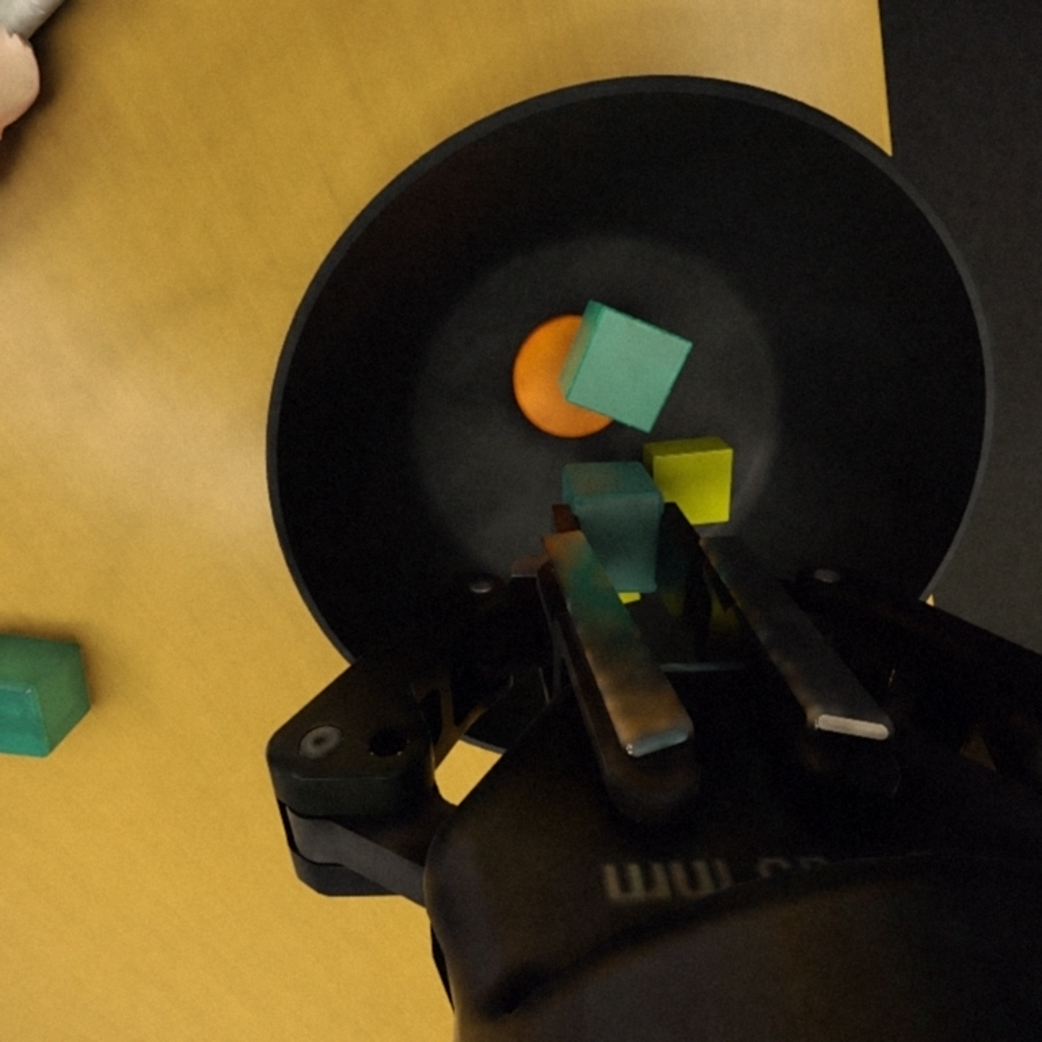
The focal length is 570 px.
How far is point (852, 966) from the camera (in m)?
0.035
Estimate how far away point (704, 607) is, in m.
0.129
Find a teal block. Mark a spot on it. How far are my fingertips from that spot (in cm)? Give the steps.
Where the fingertips would meet: pixel (611, 533), depth ≈ 17.2 cm
Teal block: pixel (600, 372), depth ≈ 15.2 cm
Ahead = object depth − fingertip depth = 15.2 − 17.2 = -2.0 cm
Right of the fingertips ≈ -0.6 cm
Down from the fingertips ≈ -4.3 cm
Straight-line distance = √(ahead² + right² + down²) = √((-2.0)² + (-0.6)² + (-4.3)²) = 4.8 cm
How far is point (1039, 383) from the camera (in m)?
1.210
